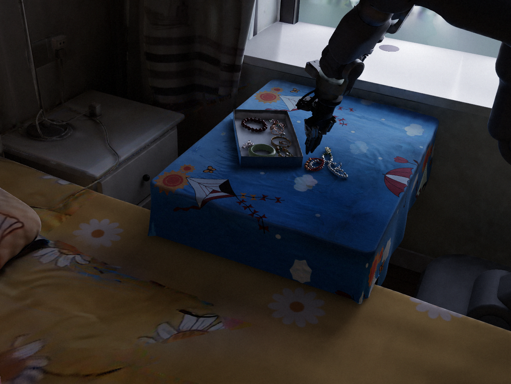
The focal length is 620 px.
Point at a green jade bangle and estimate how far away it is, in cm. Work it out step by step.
Pixel: (266, 147)
Opposite edges: (248, 150), (275, 150)
Size in the image = 275 - 248 = 27 px
Physical size ≈ 7.8 cm
Depth = focal length × physical size / size in the image = 620 × 7.8 / 27 = 179.1 cm
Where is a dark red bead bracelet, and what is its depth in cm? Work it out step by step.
Pixel: (259, 121)
Opposite edges: (241, 122), (267, 127)
Size in the image = √((267 - 241)² + (127 - 122)²) = 26 px
Physical size ≈ 8.5 cm
Depth = focal length × physical size / size in the image = 620 × 8.5 / 26 = 202.7 cm
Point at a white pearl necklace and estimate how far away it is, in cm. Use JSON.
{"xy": [327, 150], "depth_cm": 184.9}
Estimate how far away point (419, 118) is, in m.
2.099
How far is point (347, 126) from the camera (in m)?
2.010
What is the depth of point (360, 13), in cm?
126.6
